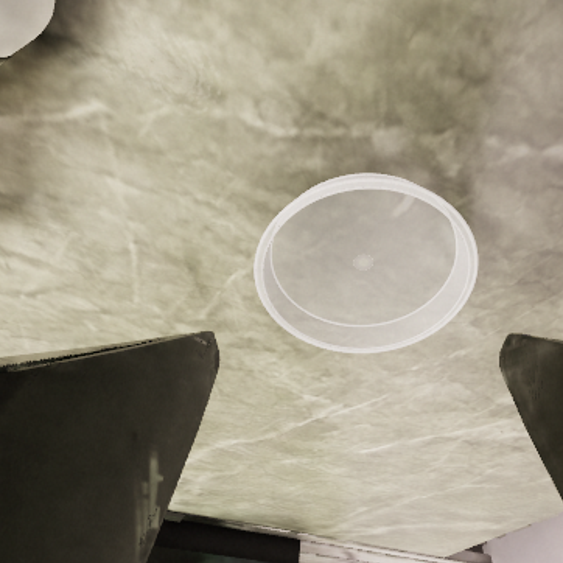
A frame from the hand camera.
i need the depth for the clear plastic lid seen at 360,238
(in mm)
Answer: 108
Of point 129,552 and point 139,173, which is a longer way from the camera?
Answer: point 139,173
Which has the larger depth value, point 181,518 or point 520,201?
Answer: point 181,518
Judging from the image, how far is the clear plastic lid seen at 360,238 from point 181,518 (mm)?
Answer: 273
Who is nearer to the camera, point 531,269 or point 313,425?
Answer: point 531,269
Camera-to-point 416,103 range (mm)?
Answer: 82
